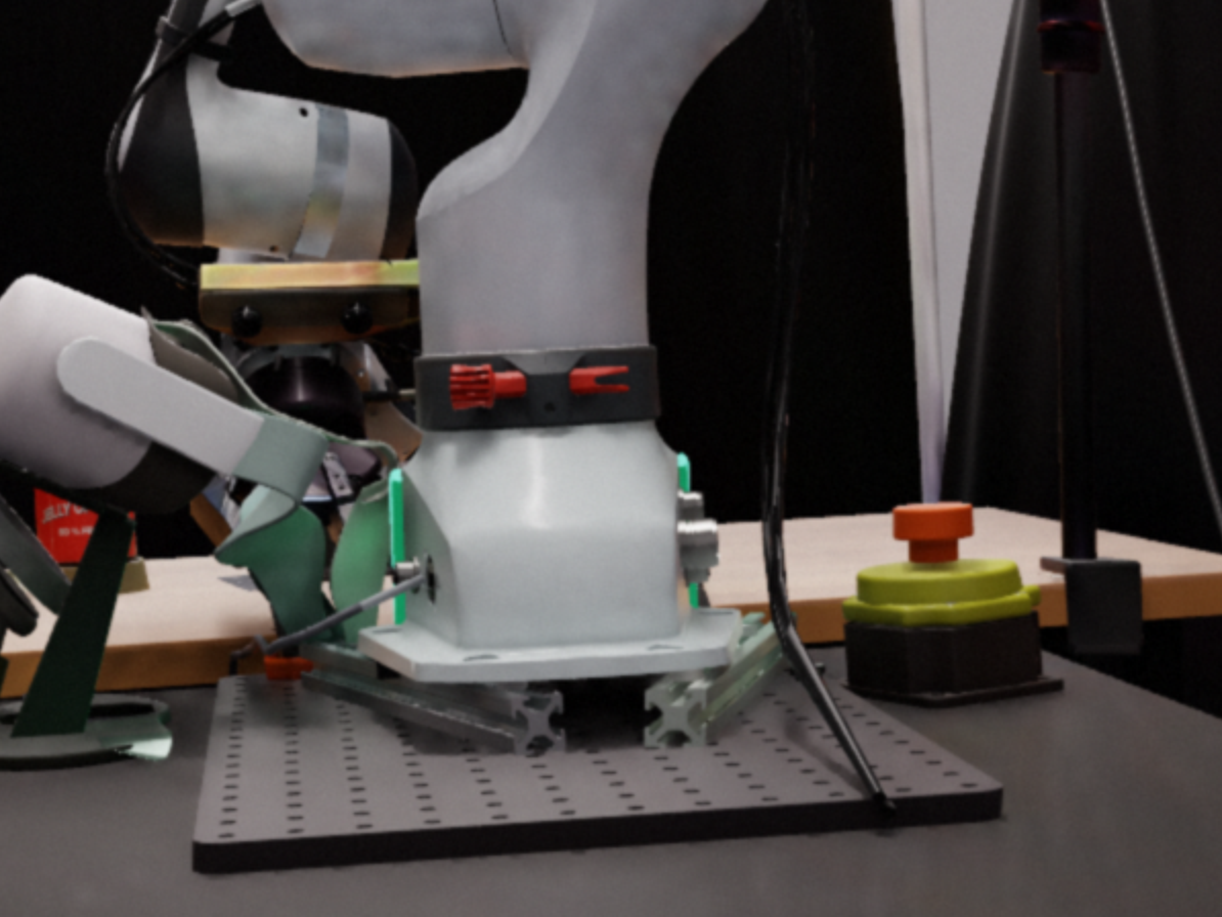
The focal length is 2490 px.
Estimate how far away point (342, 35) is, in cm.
119.2
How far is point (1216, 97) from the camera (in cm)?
187.0
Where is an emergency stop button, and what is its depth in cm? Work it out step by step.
Pixel: (897, 613)
Edges: (948, 504), (948, 708)
Apparent span = 708 − 504 = 204 px
Actual span ≈ 10.3 cm
Depth = focal length × actual span ÷ apparent span = 2490 × 10.3 ÷ 204 = 125.7 cm
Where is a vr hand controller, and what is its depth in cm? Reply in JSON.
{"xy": [9, 608], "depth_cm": 128.5}
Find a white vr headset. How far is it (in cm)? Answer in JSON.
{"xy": [172, 391], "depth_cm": 115.8}
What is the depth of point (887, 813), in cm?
92.2
